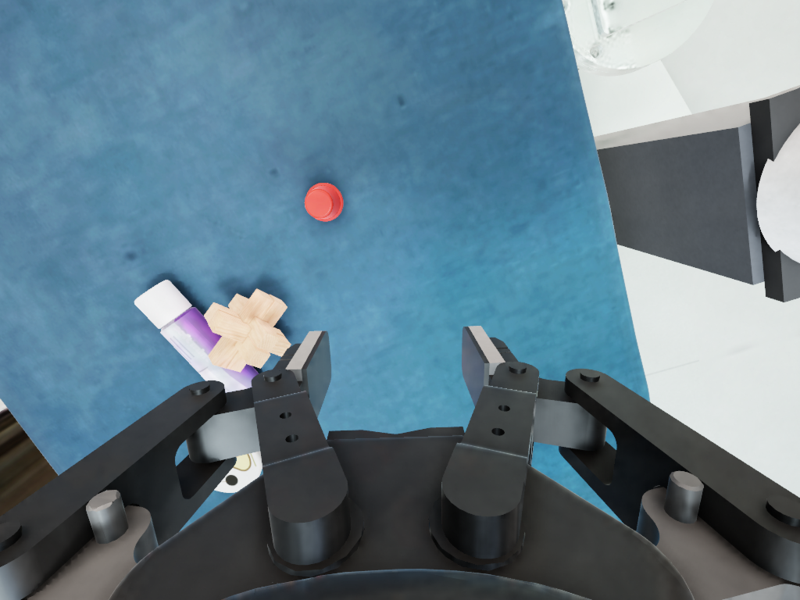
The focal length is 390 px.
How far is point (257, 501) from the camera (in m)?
0.069
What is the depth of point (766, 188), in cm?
31.0
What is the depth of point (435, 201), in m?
0.331
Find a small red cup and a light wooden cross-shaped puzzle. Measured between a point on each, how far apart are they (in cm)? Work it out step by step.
Small red cup: pixel (317, 200), depth ≈ 30.6 cm
Light wooden cross-shaped puzzle: pixel (258, 319), depth ≈ 31.9 cm
Gap in the image plane ≈ 10.8 cm
Depth gap = 31.9 - 30.6 = 1.3 cm
Straight-line distance = √(gap in the image plane² + depth gap²) = √(10.8² + 1.3²) = 10.9 cm
